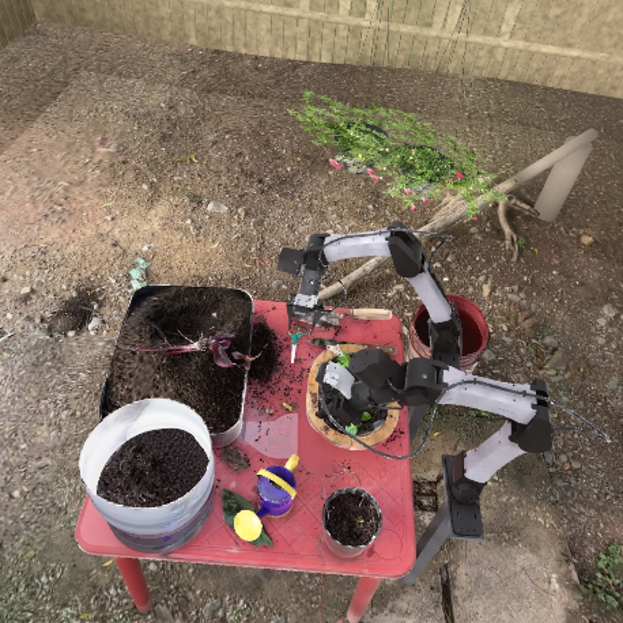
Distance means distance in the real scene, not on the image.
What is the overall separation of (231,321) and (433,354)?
60.4cm

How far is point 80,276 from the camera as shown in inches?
108.14

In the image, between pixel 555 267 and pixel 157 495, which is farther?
pixel 555 267

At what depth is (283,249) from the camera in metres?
1.562

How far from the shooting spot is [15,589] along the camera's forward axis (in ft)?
6.077

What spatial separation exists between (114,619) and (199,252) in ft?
5.508

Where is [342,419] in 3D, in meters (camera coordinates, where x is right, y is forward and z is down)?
(0.063, 1.166, 0.222)

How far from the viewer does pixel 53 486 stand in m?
2.077

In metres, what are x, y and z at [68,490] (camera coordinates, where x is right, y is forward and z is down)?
(-0.881, 2.071, 0.649)

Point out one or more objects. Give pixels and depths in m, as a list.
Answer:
- uprooted purple plant [219,343]: 1.474 m
- translucent sheet [278,433]: 1.488 m
- large plastic jug [159,509]: 1.067 m
- long wooden stick [370,264]: 2.725 m

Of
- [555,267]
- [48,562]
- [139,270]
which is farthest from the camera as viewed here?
[555,267]

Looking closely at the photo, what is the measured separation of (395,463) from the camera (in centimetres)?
145.9

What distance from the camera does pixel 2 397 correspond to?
2.296 metres

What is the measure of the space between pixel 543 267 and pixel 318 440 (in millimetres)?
2034

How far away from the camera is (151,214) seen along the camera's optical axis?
3097 mm

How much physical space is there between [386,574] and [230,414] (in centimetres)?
52.2

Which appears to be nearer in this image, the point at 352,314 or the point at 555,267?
the point at 352,314

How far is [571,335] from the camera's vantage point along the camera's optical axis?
2.722 meters
